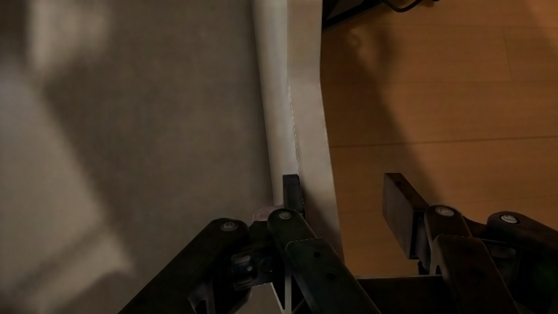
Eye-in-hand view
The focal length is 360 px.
Question: Which has the lower depth value, the surface at <472, 32> or the surface at <268, 49>?
Answer: The surface at <268, 49>

Question: What's the camera's distance to the surface at <68, 143>?
Answer: 21.3 cm

Question: Is the surface at <485, 267> more than 5 cm from where the picture was taken? Answer yes or no.
Answer: Yes

Question: please estimate depth for the surface at <326, 85>
Answer: 78.7 cm

Question: How far does the surface at <57, 233> lie from the point of view of this shot?
Answer: 20.5 cm

